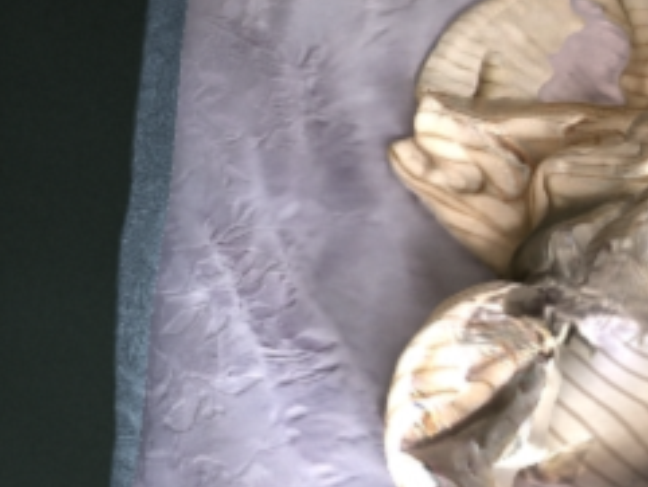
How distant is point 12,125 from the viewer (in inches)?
60.00

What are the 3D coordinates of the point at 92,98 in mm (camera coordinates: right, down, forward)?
(-210, -133, 1560)

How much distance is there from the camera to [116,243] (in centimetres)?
146.2

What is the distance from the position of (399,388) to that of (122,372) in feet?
0.80

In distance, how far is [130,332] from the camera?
1.41 metres

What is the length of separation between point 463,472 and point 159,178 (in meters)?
0.42

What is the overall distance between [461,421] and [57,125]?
0.49 m

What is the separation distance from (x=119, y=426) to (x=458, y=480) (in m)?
0.28

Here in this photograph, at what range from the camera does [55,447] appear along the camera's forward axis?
133.0 centimetres

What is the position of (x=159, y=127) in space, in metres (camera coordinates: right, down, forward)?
(-0.149, -0.106, 1.551)

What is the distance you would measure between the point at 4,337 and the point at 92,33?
35.7cm

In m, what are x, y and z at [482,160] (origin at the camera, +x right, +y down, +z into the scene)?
(0.148, -0.078, 1.546)

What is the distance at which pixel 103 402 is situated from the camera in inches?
53.63

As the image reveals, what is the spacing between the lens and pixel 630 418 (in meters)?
1.29

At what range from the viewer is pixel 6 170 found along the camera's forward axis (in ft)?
4.89

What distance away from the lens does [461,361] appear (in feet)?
4.16

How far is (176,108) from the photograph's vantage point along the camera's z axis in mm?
1570
